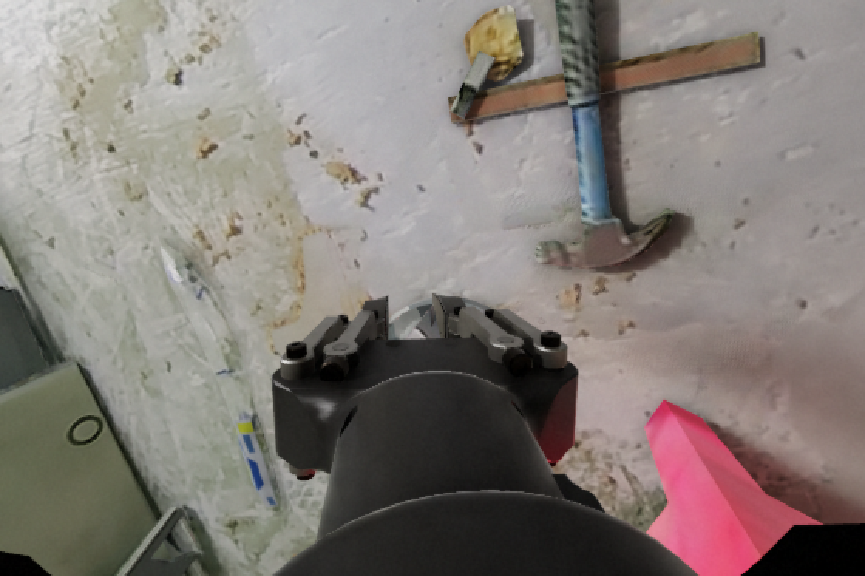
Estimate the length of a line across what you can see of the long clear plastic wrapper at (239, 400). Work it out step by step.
True size ≈ 34.2 cm
Endpoints: (177, 250), (281, 501)
Size in pixels = √((281 - 177)² + (501 - 250)²) = 272 px
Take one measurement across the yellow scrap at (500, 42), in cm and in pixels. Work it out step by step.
True size ≈ 4.6 cm
Endpoints: (466, 49), (520, 39)
Size in pixels = √((520 - 466)² + (49 - 39)²) = 55 px
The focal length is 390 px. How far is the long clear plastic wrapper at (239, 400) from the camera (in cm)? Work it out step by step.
Distance from the camera = focal length · true size / size in pixels = 390 · 34.2 / 272 = 49.0 cm
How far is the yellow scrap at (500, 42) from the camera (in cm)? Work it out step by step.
Distance from the camera = focal length · true size / size in pixels = 390 · 4.6 / 55 = 32.6 cm
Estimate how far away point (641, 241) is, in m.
0.321
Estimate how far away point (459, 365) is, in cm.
12.3
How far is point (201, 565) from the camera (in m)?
0.552
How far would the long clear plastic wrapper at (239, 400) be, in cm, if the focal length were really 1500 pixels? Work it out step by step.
Distance from the camera = focal length · true size / size in pixels = 1500 · 34.2 / 272 = 188.6 cm
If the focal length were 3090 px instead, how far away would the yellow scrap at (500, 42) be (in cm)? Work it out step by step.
Distance from the camera = focal length · true size / size in pixels = 3090 · 4.6 / 55 = 258.4 cm
